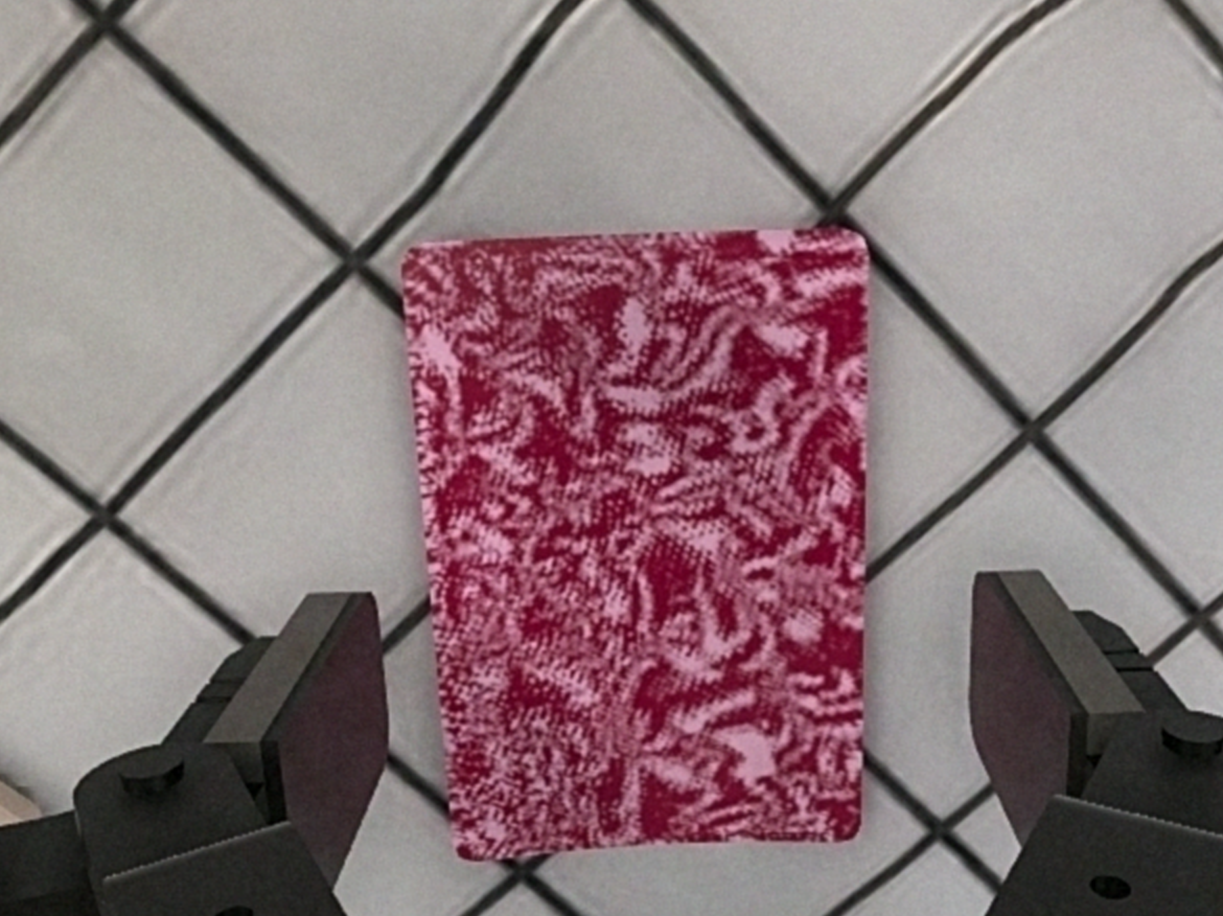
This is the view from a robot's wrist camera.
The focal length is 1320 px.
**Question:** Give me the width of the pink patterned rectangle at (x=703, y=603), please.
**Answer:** 5.8 cm

